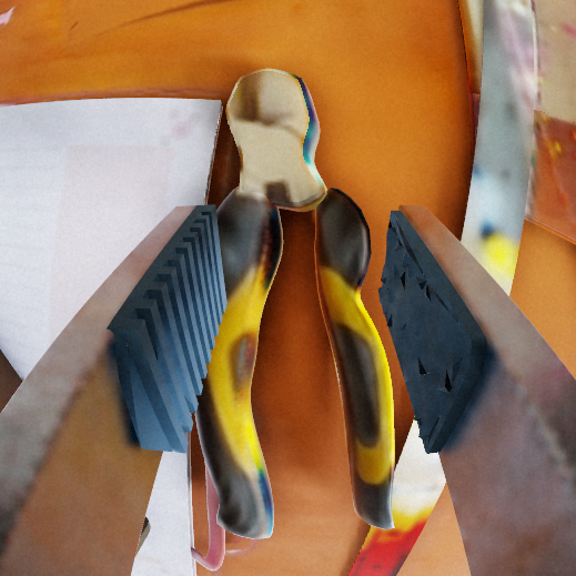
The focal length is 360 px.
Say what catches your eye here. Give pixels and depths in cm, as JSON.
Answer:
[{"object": "flat rectangular slab", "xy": [565, 132], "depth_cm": 10.2}, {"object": "long ruler", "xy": [497, 139], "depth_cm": 10.4}]

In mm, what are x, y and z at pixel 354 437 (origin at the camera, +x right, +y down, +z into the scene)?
(21, 49, 108)

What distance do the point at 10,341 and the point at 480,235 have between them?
7.05 inches

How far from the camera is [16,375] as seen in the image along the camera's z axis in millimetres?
108

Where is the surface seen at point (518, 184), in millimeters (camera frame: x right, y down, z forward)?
(83, -36, 105)

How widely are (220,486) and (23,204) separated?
0.403 ft

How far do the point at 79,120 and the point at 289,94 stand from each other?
76 mm

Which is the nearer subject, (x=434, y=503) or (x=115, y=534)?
(x=115, y=534)

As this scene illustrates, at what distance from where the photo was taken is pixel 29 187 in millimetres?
105

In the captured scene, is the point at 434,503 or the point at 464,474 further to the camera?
the point at 434,503

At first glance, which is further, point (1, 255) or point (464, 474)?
point (1, 255)

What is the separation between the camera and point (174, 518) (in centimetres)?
12.0

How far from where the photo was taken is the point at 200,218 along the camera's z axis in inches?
2.49

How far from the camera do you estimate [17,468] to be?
20 mm

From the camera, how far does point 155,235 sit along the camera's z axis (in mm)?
57

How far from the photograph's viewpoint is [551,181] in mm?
105

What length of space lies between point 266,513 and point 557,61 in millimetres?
213

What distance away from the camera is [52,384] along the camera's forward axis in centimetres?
2.8
